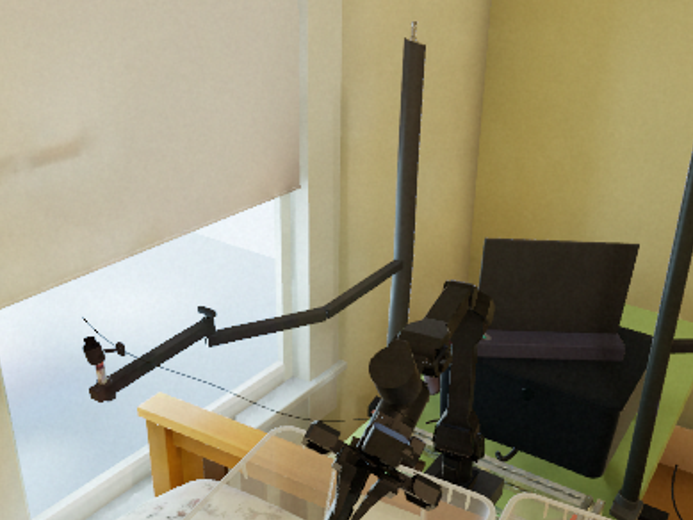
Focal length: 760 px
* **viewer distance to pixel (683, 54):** 7 ft
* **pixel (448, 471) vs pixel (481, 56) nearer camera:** pixel (448, 471)
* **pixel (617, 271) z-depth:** 5 ft
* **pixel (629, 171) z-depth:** 8 ft
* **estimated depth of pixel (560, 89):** 8 ft
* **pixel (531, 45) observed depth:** 8 ft
